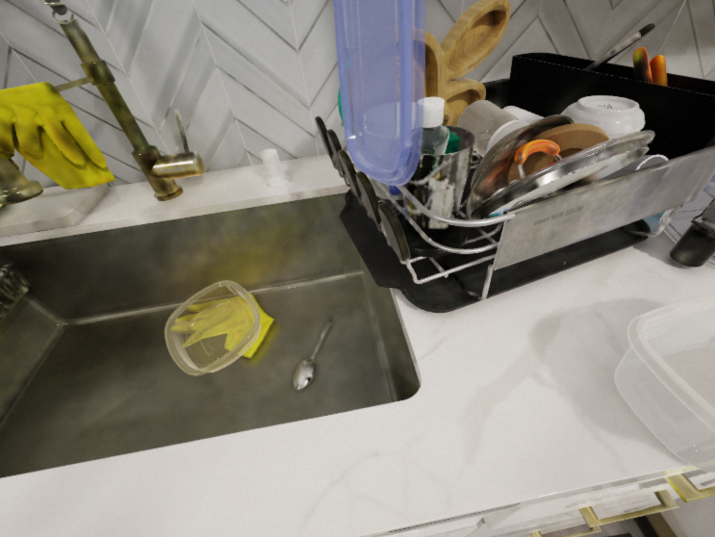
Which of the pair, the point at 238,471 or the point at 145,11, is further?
the point at 145,11

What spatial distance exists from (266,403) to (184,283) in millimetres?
333

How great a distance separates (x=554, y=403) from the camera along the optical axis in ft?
0.83

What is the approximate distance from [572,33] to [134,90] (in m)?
0.82

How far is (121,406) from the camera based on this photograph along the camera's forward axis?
1.779 ft

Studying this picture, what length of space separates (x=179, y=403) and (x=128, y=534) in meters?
0.35

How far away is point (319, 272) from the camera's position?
70.2 cm

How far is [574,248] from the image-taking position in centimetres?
37.6

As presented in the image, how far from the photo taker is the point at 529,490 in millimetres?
215

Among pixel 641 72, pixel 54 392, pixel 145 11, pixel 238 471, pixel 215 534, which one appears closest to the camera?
pixel 215 534

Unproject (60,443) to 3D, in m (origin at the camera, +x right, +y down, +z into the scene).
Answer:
(-0.492, 0.289, 0.505)

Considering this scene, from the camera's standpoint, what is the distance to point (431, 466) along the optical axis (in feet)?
0.76

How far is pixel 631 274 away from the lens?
1.132 ft

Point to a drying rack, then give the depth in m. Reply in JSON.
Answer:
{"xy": [604, 205], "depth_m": 0.274}

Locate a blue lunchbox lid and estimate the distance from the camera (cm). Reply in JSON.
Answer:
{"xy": [395, 54], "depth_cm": 16.7}

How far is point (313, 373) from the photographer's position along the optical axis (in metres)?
0.55

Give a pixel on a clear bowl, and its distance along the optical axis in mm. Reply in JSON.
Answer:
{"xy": [237, 320], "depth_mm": 626}

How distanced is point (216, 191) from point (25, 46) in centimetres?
34.0

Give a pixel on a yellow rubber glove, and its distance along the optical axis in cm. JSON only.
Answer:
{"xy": [57, 154], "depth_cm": 41.7}

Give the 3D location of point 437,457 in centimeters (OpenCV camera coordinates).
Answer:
(6.2, 14.7, 23.5)

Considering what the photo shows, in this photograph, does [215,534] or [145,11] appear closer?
[215,534]
